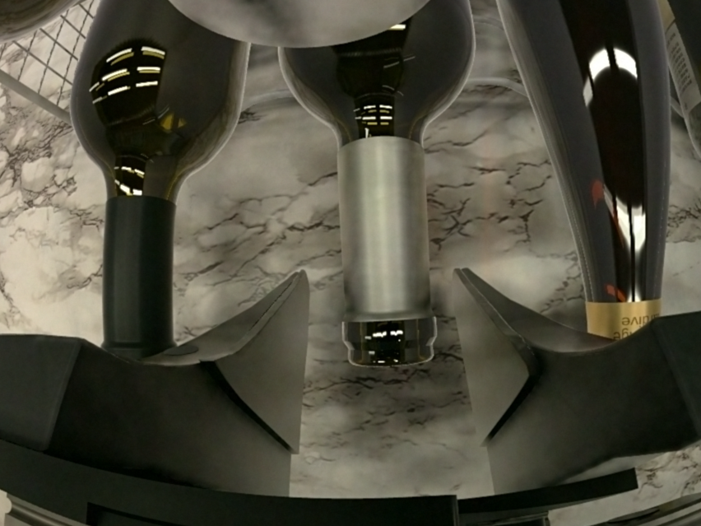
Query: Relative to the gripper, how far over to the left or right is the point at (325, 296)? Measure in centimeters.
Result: 2.5 left
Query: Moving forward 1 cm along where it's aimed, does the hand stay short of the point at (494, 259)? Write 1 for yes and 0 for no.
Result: 1
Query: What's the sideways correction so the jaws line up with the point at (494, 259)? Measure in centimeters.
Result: 4.9 right
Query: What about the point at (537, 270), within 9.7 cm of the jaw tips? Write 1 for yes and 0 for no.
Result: 1
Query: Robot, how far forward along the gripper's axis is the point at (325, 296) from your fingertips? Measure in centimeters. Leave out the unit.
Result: 1.1
